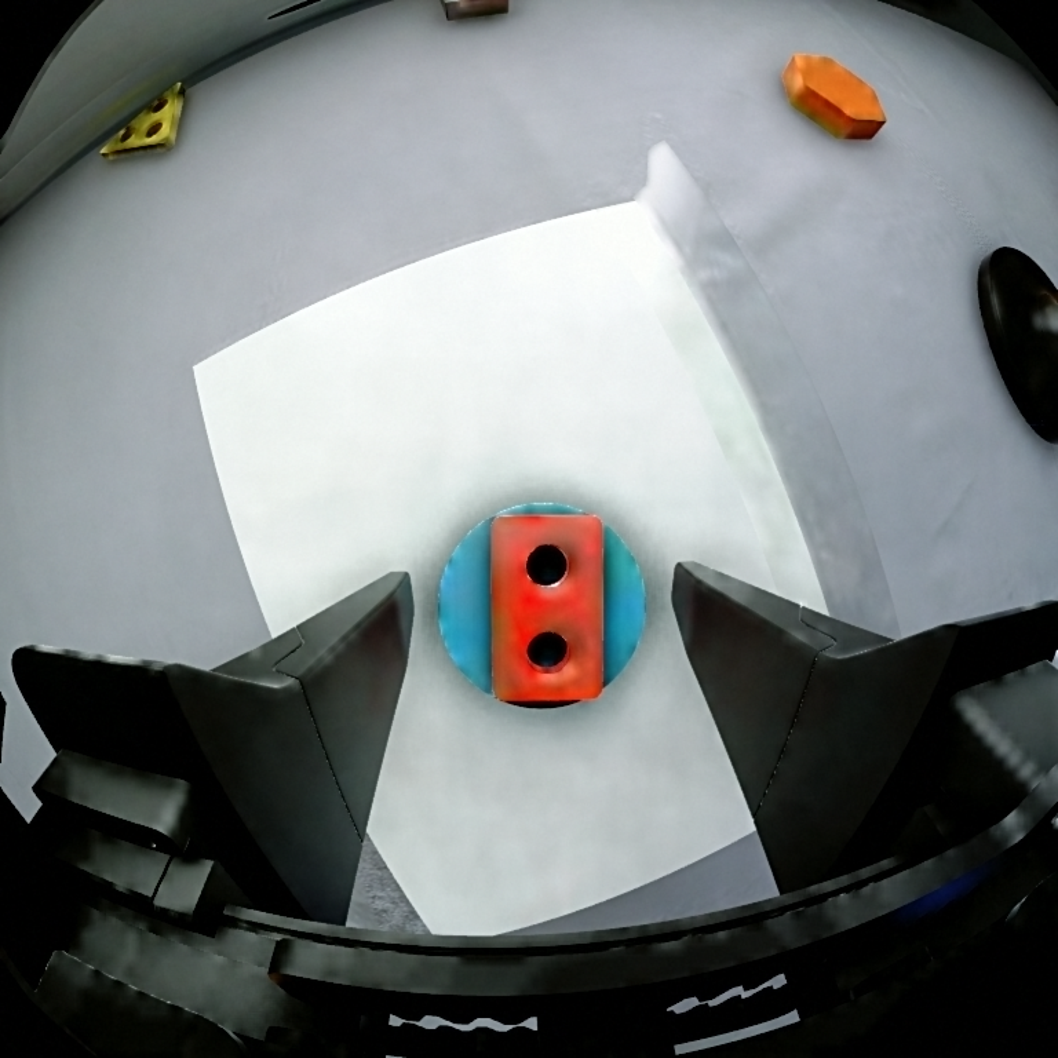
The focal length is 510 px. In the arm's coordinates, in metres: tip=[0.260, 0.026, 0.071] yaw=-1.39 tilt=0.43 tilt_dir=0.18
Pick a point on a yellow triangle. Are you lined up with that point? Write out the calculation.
Yellow triangle: at (159, 116)
Spot straight below the gripper: (543, 588)
Offset right in the picture ~ -0.169 m
Offset up in the picture ~ 0.211 m
Picture right, in the arm's axes = (cos(yaw), sin(yaw)) = (cos(-1.39), sin(-1.39)) = (0.180, -0.984)
Picture up, in the arm's axes = (-sin(yaw), cos(yaw)) = (0.984, 0.180)
Move = offset right * picture right + offset up * picture up = -0.169 * (0.180, -0.984) + 0.211 * (0.984, 0.180) = (0.177, 0.204) m
Target = tip + move = (0.260, 0.026) + (0.177, 0.204) = (0.437, 0.230) m
Distance to move = sqrt(0.177**2 + 0.204**2) = 0.270 m
Lined up (within 0.02 m)? 0.270 >= 0.02, so no
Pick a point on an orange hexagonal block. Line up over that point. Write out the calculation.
Orange hexagonal block: at (839, 94)
Spot straight below the gripper: (543, 588)
Offset right in the picture ~ 0.139 m
Offset up in the picture ~ 0.202 m
Picture right, in the arm's axes = (cos(yaw), sin(yaw)) = (cos(-1.39), sin(-1.39)) = (0.180, -0.984)
Picture up, in the arm's axes = (-sin(yaw), cos(yaw)) = (0.984, 0.180)
Move = offset right * picture right + offset up * picture up = 0.139 * (0.180, -0.984) + 0.202 * (0.984, 0.180) = (0.224, -0.100) m
Target = tip + move = (0.260, 0.026) + (0.224, -0.100) = (0.484, -0.074) m
Distance to move = sqrt(0.224**2 + (-0.100)**2) = 0.245 m
Lined up to begin with (within 0.02 m)? 0.245 >= 0.02, so no
